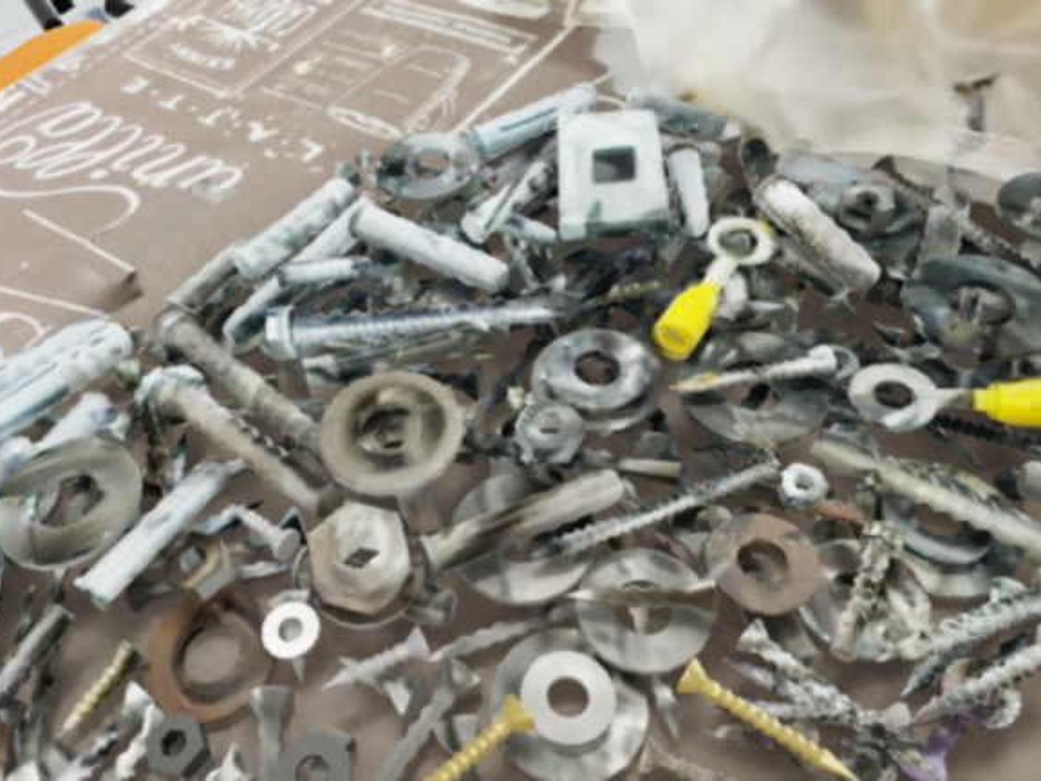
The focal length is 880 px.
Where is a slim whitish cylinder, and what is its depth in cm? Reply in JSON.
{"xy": [96, 583], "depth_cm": 15.3}
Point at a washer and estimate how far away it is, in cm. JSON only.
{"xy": [929, 313], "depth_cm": 15.3}
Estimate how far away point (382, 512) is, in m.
0.147
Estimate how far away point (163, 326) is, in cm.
18.7
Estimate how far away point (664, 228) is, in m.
0.177
